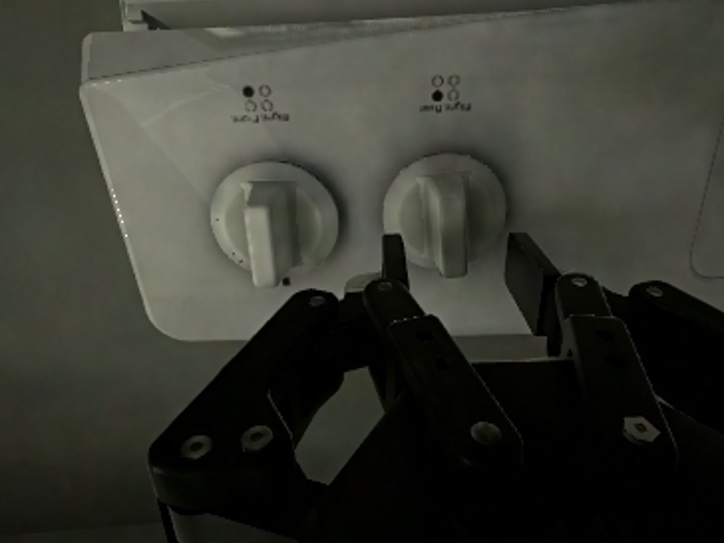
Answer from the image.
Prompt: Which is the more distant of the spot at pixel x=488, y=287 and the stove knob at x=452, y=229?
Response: the spot at pixel x=488, y=287

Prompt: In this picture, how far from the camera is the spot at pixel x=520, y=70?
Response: 169 mm

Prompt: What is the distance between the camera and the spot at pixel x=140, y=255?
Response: 214 mm

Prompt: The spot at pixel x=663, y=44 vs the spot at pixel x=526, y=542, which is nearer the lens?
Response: the spot at pixel x=526, y=542

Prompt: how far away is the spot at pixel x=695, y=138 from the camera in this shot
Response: 179 mm

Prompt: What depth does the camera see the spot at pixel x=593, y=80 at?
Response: 169 mm

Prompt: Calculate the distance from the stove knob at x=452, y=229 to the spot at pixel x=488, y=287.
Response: 61 mm

